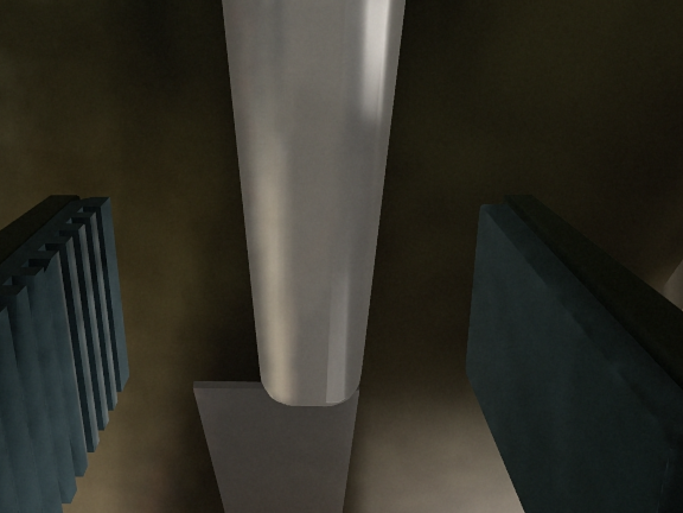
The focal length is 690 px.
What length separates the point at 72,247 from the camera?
0.07m

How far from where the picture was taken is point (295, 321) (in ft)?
0.36

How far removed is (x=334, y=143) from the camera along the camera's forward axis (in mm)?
82

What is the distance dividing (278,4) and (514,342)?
4.1 cm

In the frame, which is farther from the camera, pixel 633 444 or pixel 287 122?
pixel 287 122

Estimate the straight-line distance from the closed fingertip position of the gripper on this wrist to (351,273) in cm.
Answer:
1.9

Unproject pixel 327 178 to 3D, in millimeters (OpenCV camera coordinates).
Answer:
(-2, -10, 87)

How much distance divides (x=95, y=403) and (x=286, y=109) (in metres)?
0.04

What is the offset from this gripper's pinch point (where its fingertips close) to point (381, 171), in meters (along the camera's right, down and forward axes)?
(0.011, -0.015, 0.006)

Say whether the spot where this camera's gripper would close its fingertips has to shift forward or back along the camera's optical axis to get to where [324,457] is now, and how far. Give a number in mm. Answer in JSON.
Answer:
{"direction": "forward", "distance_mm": 82}

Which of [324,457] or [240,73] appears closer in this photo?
[240,73]

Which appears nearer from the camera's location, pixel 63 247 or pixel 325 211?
pixel 63 247

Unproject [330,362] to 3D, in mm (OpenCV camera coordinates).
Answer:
(-2, 18, 121)

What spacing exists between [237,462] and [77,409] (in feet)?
0.35

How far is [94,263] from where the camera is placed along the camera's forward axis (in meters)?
0.07

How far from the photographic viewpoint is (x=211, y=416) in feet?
0.49

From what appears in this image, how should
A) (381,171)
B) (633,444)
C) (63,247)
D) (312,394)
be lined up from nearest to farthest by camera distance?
1. (633,444)
2. (63,247)
3. (381,171)
4. (312,394)

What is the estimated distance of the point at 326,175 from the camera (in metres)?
0.09

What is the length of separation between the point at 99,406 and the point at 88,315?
1.1 cm

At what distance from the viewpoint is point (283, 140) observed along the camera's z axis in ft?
0.27

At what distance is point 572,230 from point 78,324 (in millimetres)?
50

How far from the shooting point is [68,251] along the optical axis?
0.07m

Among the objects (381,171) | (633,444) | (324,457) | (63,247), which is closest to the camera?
(633,444)

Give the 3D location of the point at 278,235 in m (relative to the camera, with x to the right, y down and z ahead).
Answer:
(-0.009, -0.003, 0.095)

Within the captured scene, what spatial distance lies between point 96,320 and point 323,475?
112 millimetres

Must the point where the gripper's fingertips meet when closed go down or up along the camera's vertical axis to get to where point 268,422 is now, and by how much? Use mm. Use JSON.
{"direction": "down", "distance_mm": 32}

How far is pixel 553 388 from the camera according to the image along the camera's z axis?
0.06 meters
